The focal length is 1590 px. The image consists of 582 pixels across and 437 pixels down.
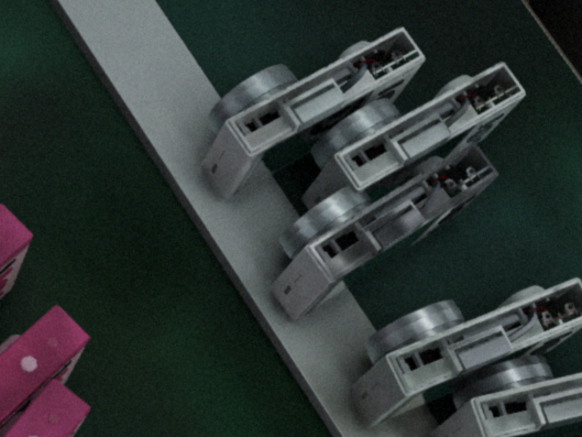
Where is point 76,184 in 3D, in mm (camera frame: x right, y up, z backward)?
(-110, 18, -820)

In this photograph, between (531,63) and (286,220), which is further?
(531,63)

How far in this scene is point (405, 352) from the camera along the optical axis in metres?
0.754

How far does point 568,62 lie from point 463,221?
13.1 centimetres

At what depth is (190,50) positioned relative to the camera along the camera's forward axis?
0.859 metres

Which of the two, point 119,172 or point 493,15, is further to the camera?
point 493,15

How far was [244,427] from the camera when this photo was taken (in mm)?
792

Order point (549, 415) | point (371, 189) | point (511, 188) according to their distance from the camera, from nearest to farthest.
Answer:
point (549, 415), point (371, 189), point (511, 188)

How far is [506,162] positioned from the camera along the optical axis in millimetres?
886

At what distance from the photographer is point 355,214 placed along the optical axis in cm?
77.9

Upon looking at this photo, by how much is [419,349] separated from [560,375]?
0.374 ft

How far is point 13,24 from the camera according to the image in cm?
84.6

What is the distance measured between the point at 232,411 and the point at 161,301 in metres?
0.067

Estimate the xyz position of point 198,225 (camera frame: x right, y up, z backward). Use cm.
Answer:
(-4.8, -0.3, -82.6)

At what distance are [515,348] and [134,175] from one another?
0.217 meters

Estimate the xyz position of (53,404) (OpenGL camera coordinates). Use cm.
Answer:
(-10.4, -8.2, -70.0)

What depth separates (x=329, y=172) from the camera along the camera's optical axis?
2.623ft

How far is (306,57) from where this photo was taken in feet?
2.878

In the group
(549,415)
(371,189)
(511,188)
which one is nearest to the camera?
(549,415)

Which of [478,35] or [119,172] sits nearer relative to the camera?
[119,172]

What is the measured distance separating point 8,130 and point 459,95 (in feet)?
0.770

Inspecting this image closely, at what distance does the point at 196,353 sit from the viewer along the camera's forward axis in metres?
0.801

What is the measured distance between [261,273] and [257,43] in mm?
136
